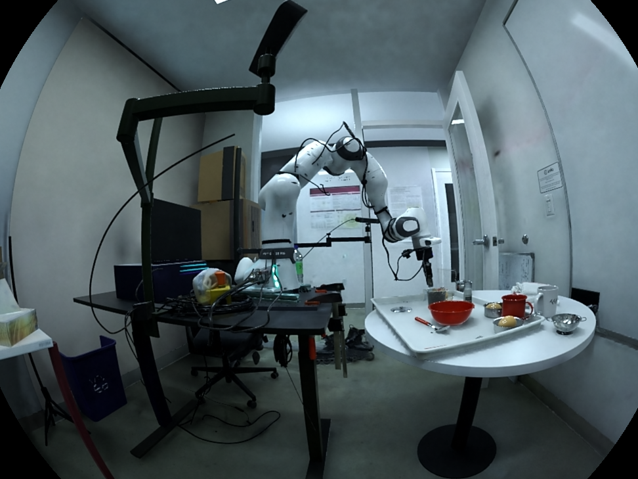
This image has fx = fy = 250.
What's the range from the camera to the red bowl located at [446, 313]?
656 mm.
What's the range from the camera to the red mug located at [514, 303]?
554 mm.
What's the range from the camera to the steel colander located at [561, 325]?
386 mm.
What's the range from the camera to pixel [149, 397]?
872 mm.
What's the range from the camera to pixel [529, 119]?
971 mm.
